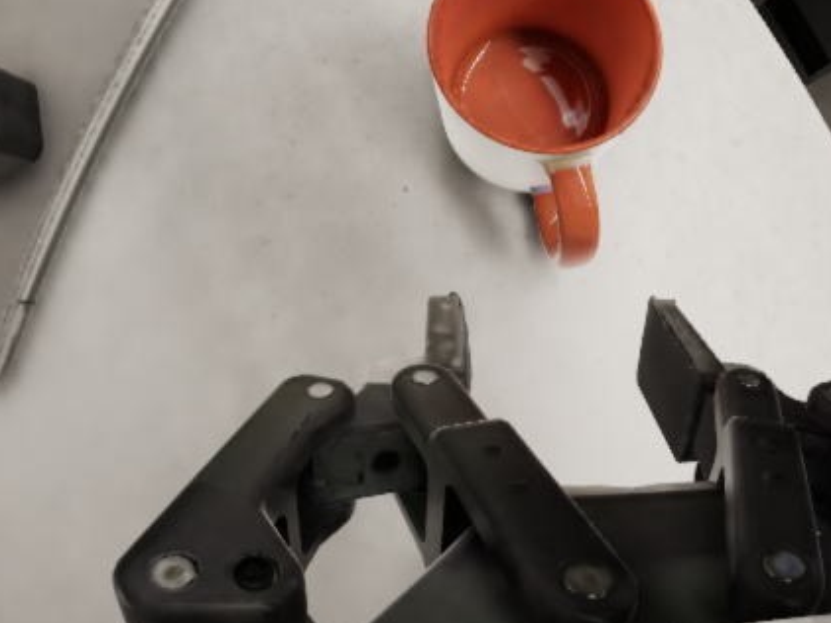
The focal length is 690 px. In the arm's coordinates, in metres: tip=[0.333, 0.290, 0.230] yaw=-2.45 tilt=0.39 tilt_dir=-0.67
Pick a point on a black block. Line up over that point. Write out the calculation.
Black block: pixel (4, 129)
Spot straight below the gripper: (516, 311)
Gap right in the picture ≈ -0.243 m
Gap up in the picture ≈ 0.080 m
Picture right, in the arm's axes = (cos(yaw), sin(yaw)) = (cos(-2.45), sin(-2.45)) = (-0.770, -0.638)
Picture up, in the arm's axes = (-sin(yaw), cos(yaw)) = (0.638, -0.770)
Move = gap right × picture right + gap up × picture up = -0.243 × (-0.770, -0.638) + 0.080 × (0.638, -0.770) = (0.238, 0.093) m
Target = tip + move = (0.333, 0.290) + (0.238, 0.093) = (0.571, 0.383) m
Length of the move = √(0.238² + 0.093²) = 0.256 m
Lined up before the move (within 0.02 m)? 0.256 ≥ 0.02, so no
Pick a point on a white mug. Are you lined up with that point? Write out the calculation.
White mug: pixel (577, 20)
Spot straight below the gripper: (516, 311)
Gap right in the picture ≈ 0.023 m
Gap up in the picture ≈ 0.129 m
Picture right, in the arm's axes = (cos(yaw), sin(yaw)) = (cos(-2.45), sin(-2.45)) = (-0.770, -0.638)
Picture up, in the arm's axes = (-sin(yaw), cos(yaw)) = (0.638, -0.770)
Move = gap right × picture right + gap up × picture up = 0.023 × (-0.770, -0.638) + 0.129 × (0.638, -0.770) = (0.065, -0.114) m
Target = tip + move = (0.333, 0.290) + (0.065, -0.114) = (0.398, 0.176) m
Length of the move = √(0.065² + (-0.114)²) = 0.131 m
Lined up (within 0.02 m)? 0.131 ≥ 0.02, so no
